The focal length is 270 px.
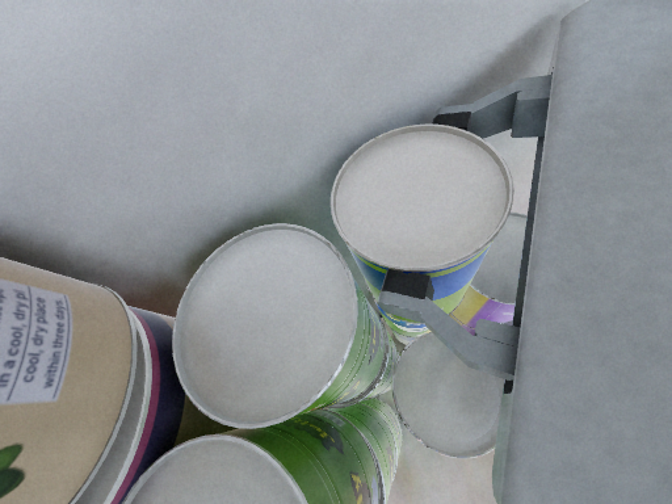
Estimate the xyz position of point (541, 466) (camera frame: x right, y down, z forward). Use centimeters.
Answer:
(4.7, 4.9, 6.2)

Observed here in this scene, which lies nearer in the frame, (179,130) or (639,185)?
(639,185)

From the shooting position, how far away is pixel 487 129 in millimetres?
135

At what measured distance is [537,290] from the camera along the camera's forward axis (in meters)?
0.08

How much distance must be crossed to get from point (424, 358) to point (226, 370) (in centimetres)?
13.6

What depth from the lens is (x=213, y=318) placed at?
123 millimetres

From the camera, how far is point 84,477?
9.4 cm

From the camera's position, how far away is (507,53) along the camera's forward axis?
0.448 ft

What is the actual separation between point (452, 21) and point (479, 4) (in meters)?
0.01

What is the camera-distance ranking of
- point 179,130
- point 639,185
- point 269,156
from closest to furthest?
point 639,185, point 179,130, point 269,156

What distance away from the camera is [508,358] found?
0.261ft

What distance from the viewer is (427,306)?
96mm

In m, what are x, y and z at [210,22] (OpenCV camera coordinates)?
(-0.037, -0.068, 0.081)

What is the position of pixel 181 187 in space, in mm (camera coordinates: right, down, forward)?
(-67, -28, 119)

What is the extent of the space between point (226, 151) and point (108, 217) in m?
0.06

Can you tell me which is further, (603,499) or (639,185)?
(639,185)

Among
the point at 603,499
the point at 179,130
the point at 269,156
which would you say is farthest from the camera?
the point at 269,156

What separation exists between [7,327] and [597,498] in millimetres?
153

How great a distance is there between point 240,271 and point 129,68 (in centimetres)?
8.1

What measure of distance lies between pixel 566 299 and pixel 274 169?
0.12m

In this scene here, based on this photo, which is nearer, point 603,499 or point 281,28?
point 603,499

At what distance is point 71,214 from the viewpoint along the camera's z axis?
108 millimetres

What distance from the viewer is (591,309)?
0.07m
